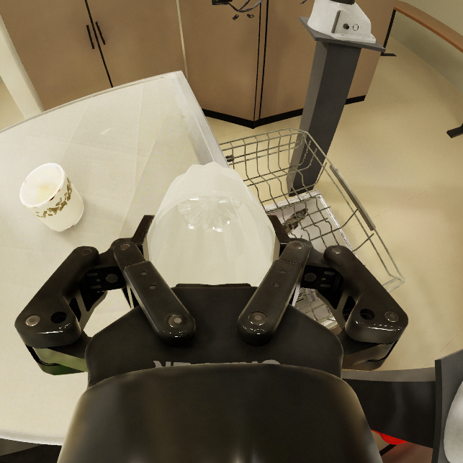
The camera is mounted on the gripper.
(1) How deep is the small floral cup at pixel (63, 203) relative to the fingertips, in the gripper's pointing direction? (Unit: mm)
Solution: 104 mm
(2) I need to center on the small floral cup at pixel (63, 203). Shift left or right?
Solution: Left
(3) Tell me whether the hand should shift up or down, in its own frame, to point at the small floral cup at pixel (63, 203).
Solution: Down
